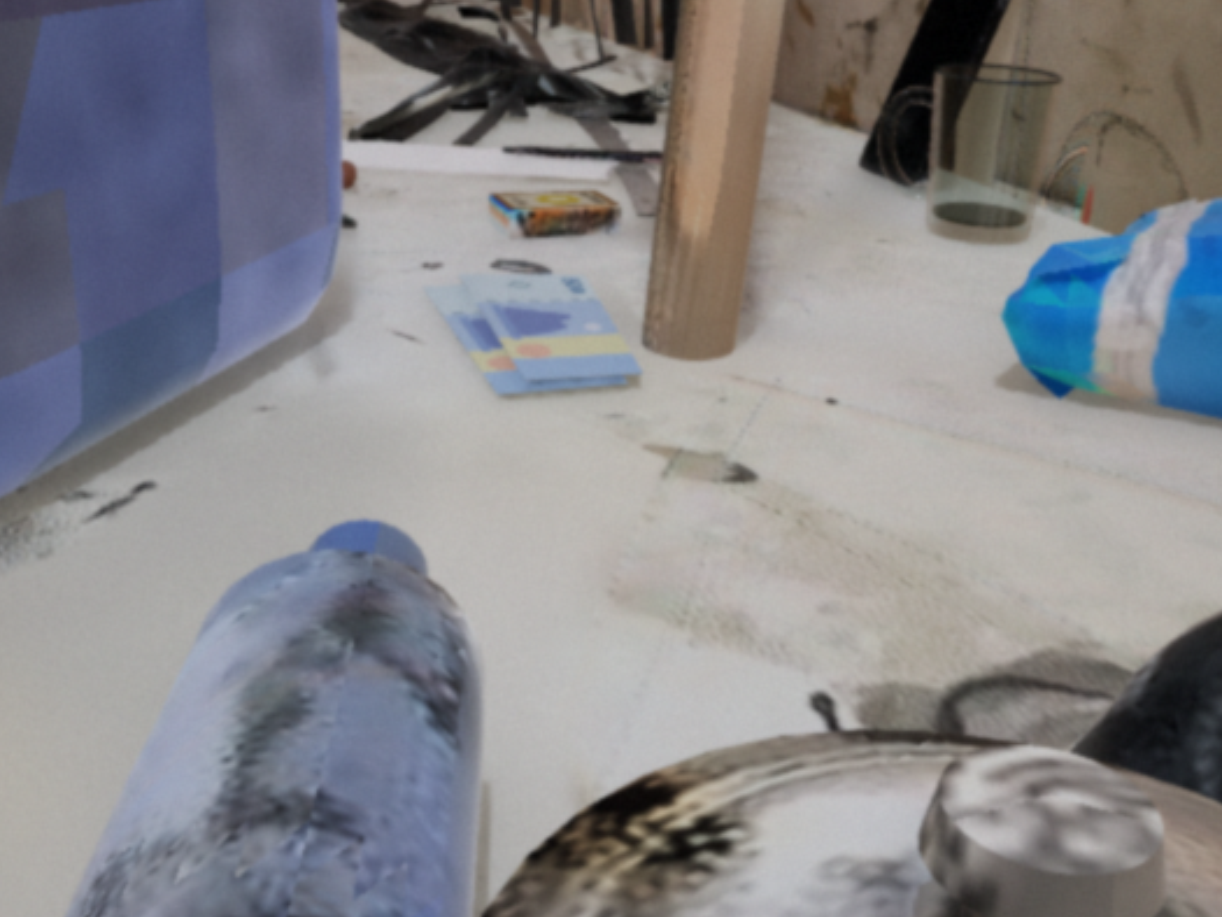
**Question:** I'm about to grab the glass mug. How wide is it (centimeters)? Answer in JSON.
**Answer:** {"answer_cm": 8.9}

